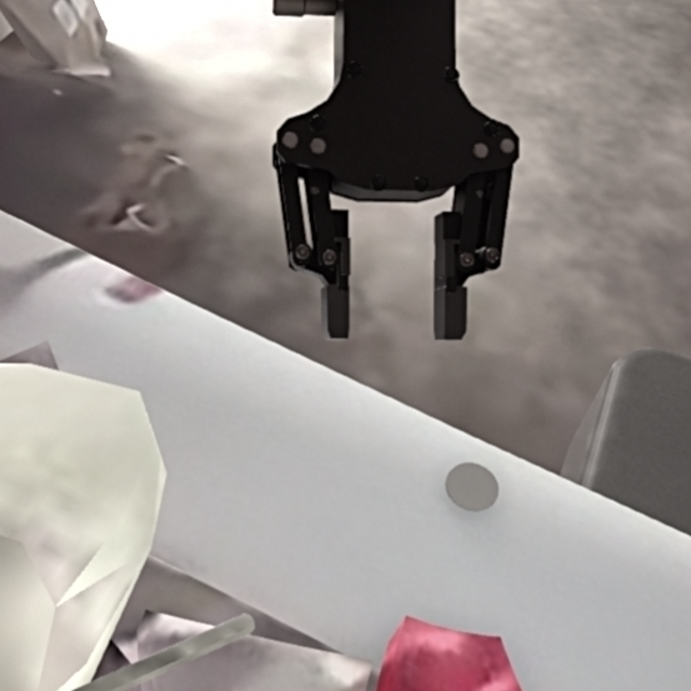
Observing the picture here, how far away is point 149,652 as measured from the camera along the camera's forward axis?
0.313 metres

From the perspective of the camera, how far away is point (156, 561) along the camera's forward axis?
0.347m

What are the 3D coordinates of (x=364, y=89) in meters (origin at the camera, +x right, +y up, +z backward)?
(0.007, 0.093, -0.314)

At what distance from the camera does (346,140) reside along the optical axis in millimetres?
313

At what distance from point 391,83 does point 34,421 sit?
0.733ft

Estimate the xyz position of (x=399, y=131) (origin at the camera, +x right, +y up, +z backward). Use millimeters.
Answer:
(19, 78, -316)

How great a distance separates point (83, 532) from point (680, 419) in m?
0.969

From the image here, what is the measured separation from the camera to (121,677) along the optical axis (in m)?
0.107

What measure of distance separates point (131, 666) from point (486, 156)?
251 mm

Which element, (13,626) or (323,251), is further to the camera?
(323,251)

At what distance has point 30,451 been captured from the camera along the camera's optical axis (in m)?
0.126

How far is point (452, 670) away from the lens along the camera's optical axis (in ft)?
1.062

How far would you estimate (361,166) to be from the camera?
1.029 feet

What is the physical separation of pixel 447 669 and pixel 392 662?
0.021 m

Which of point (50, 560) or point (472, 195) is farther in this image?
point (472, 195)

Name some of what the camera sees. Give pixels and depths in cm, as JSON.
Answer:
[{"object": "grey disc", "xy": [474, 486], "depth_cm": 38.2}]

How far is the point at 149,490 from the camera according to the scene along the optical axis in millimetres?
127
